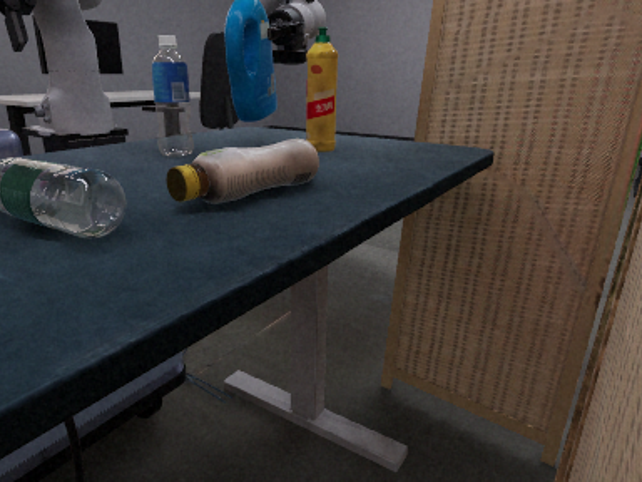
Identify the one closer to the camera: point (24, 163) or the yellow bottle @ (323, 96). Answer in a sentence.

Between point (24, 163) and the yellow bottle @ (323, 96), the one more in the foreground is point (24, 163).

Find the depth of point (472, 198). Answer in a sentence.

The range from the camera to point (472, 198) is 113 cm.

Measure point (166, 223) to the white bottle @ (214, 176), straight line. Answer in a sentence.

Point (166, 223) and the white bottle @ (214, 176) sit about 8 cm from each other.

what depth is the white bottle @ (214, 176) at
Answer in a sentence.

Along the camera's viewing axis, the white bottle @ (214, 176) is 54 cm out.

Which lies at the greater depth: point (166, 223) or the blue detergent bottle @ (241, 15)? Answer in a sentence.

Of point (166, 223) and the blue detergent bottle @ (241, 15), the more remote from the camera is the blue detergent bottle @ (241, 15).

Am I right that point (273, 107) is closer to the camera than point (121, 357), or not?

Nope.

